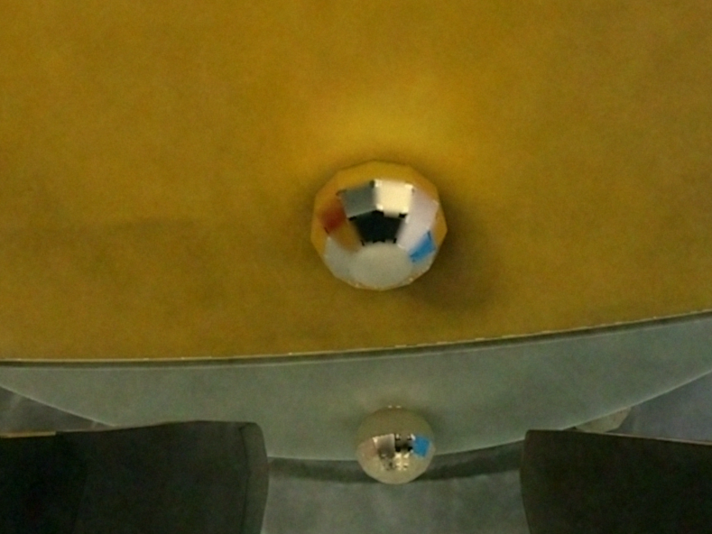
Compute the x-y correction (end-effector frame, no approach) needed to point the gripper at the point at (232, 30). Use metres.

0.020 left, 0.057 up

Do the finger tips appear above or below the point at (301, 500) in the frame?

above

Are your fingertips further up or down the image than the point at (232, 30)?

down

